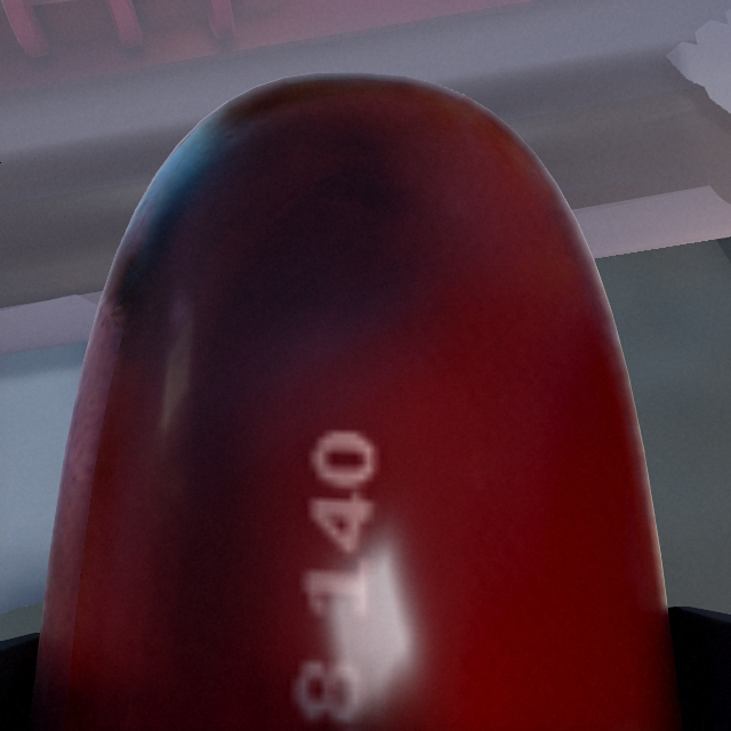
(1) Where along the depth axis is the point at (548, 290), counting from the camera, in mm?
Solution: ~78 millimetres.
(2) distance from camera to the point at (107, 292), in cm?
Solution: ~8.1 centimetres.
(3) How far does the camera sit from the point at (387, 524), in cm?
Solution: ~6.6 centimetres.
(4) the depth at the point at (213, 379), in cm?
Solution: ~7.0 centimetres.
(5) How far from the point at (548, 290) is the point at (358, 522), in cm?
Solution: ~3.3 centimetres.
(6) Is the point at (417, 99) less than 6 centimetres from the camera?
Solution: No.
